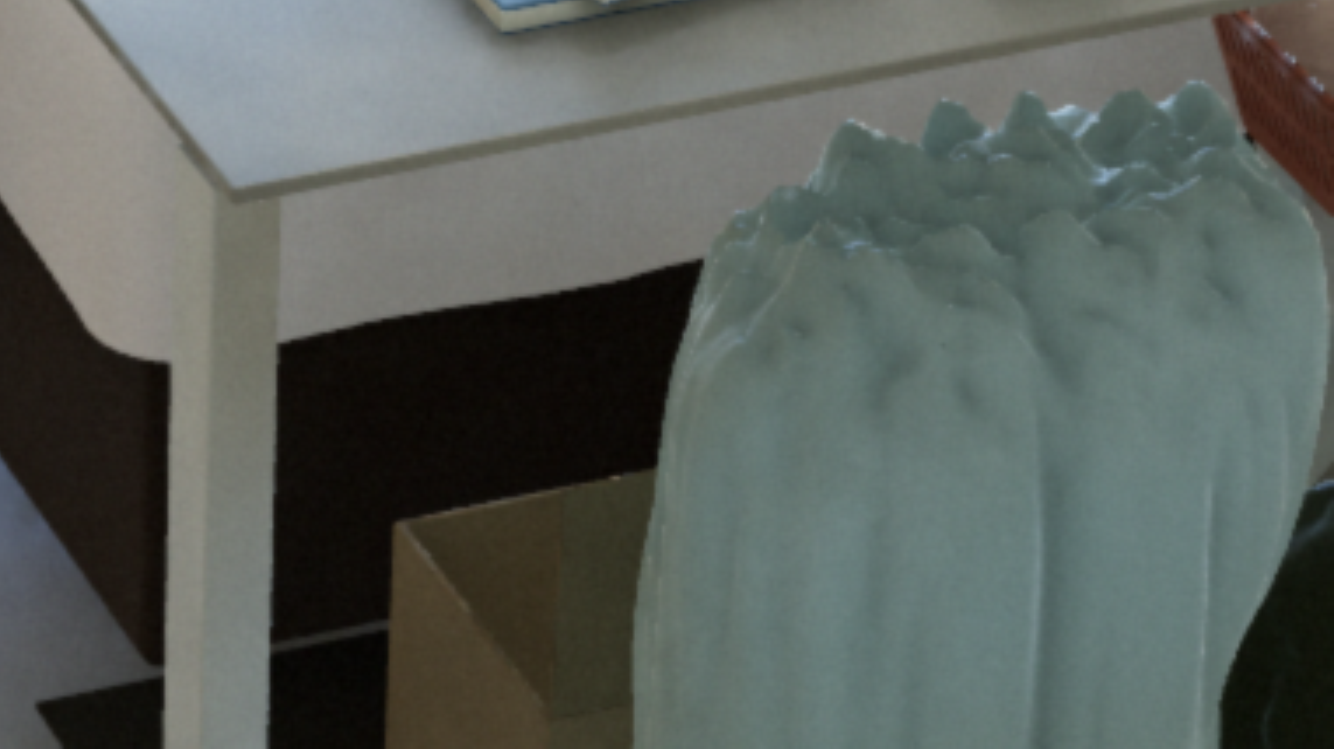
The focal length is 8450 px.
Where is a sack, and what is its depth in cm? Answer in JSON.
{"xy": [1101, 446], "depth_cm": 356.0}
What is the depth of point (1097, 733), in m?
3.617
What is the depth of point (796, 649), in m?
3.577
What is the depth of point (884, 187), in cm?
360.5
